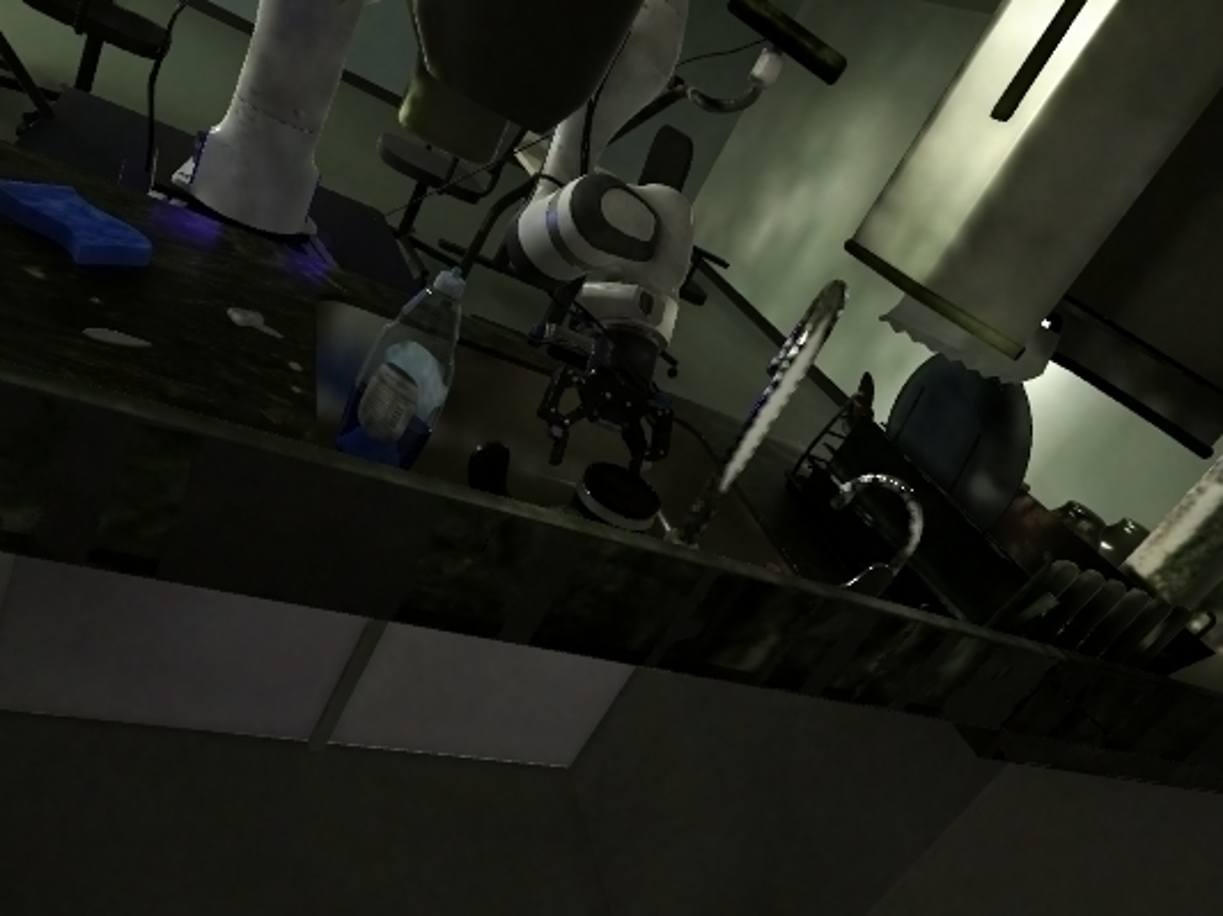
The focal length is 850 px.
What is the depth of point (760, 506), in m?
1.046
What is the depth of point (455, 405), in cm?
106.4
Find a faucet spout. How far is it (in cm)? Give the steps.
Position in the image: (712, 494)
Opposite edges: (678, 537), (844, 281)
Span in the image = sqrt((844 - 678)**2 + (537 - 281)**2) = 305 px
Real span ~ 23.3 cm
Distance = focal length * real span / span in the image = 850 * 23.3 / 305 = 64.9 cm
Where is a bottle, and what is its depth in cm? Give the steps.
Position in the image: (416, 352)
Opposite edges: (365, 359), (447, 394)
Span in the image = sqrt((447 - 365)**2 + (394 - 359)**2) = 89 px
Real span ~ 10.0 cm
Distance = focal length * real span / span in the image = 850 * 10.0 / 89 = 95.5 cm
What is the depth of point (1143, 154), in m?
0.528
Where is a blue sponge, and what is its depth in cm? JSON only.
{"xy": [74, 230], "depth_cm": 72.3}
